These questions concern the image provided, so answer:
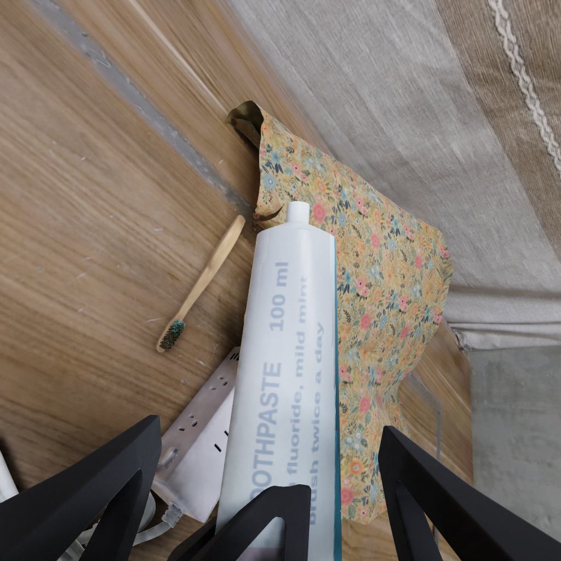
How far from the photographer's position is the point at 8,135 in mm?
246

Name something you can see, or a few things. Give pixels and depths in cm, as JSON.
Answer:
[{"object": "toothpaste tube", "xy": [274, 372], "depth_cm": 13.6}]

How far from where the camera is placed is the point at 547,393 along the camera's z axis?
825 mm

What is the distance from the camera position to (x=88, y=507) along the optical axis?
65 millimetres

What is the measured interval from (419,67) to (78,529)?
58.1 centimetres

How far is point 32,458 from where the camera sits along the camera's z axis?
0.715 feet

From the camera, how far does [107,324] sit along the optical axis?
269 mm

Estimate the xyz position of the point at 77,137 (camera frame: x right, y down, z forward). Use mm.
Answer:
(-174, -122, 282)

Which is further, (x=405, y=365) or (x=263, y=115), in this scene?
(x=405, y=365)

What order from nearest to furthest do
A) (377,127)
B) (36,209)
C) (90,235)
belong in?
1. (36,209)
2. (90,235)
3. (377,127)

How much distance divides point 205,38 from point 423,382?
72.4 centimetres

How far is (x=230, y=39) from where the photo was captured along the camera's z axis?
1.521ft

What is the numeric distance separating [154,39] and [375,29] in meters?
0.291

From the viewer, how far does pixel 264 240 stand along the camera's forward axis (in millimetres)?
144

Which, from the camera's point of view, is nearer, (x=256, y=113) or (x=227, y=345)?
(x=227, y=345)

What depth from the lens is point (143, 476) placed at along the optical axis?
0.090m

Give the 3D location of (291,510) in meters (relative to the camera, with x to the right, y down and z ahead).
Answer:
(0.005, 0.094, 0.134)

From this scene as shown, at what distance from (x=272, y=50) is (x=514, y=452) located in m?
1.004
